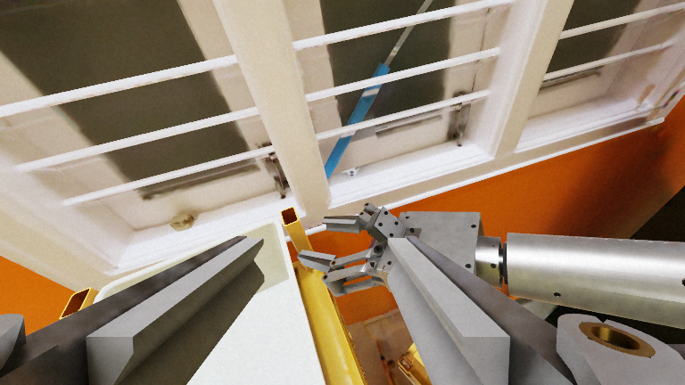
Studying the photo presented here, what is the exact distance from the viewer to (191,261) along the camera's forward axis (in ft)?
0.221

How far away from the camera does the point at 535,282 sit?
0.524ft

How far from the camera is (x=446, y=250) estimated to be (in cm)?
20.1

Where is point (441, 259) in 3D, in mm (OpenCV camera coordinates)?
(30, 20, 69)

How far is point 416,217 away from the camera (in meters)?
0.248

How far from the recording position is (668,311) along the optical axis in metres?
0.126

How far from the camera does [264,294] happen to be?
380 mm

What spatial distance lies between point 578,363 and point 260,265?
0.379 m

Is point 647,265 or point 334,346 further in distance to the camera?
point 334,346

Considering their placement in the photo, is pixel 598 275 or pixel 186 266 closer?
pixel 186 266

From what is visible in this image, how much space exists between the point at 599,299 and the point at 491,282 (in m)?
0.059

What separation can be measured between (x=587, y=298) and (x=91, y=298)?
1.596 feet

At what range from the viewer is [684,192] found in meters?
0.410

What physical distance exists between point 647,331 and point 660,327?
0.033 metres

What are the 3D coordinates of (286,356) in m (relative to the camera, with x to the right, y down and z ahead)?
(-0.076, 0.223, 0.309)

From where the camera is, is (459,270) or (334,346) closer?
(459,270)

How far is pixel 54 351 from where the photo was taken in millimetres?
33

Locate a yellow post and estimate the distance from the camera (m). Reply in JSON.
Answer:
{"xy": [296, 229], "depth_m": 0.319}
